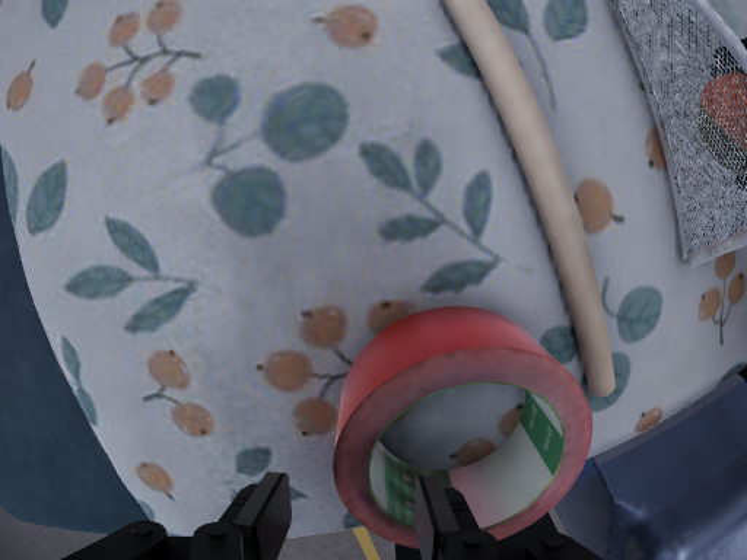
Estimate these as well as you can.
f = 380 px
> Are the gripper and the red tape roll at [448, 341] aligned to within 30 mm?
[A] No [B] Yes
A
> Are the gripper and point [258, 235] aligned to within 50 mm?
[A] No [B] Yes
A
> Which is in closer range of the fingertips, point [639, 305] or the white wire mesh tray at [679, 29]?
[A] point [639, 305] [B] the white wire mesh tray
A
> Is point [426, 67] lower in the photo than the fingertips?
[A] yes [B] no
B
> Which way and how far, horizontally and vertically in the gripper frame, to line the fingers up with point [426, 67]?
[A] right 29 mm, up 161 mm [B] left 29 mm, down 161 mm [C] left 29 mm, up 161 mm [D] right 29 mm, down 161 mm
A
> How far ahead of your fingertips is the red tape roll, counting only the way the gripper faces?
9 mm
